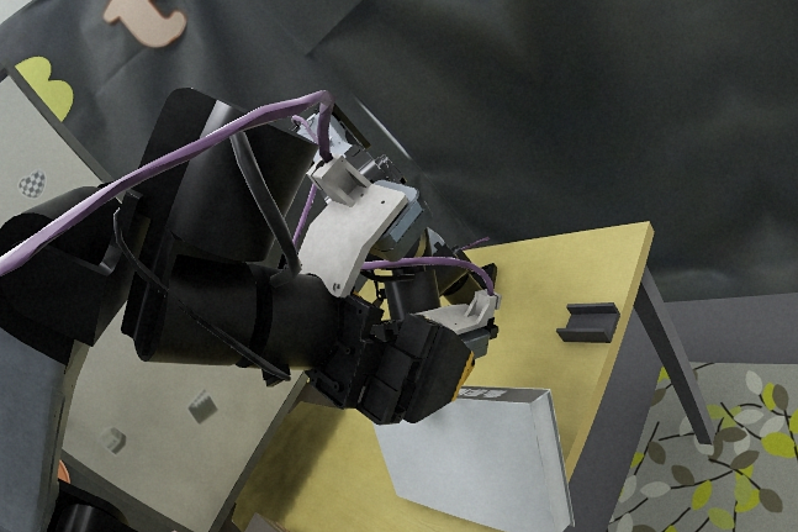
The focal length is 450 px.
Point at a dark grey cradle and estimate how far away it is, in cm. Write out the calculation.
Position in the image: (595, 327)
Endpoints: (588, 303), (588, 343)
Size in pixels = 343 - 303 = 40 px
Real size ~ 5.7 cm
Distance from the camera = focal length * real size / size in pixels = 450 * 5.7 / 40 = 64.1 cm
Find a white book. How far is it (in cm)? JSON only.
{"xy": [450, 469], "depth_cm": 50.2}
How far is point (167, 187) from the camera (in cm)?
15.9
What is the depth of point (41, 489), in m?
0.179
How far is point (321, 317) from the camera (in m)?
0.239
